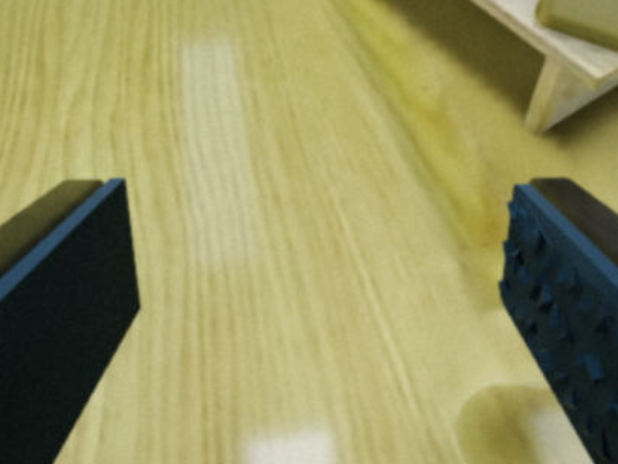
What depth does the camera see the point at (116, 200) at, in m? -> Roughly 0.089 meters
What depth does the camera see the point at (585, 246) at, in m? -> Roughly 0.069 meters
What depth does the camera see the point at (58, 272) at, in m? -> Roughly 0.069 meters
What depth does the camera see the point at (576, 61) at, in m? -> Roughly 0.264 meters
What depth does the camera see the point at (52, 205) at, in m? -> Roughly 0.083 meters
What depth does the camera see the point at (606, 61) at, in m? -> Roughly 0.263 meters
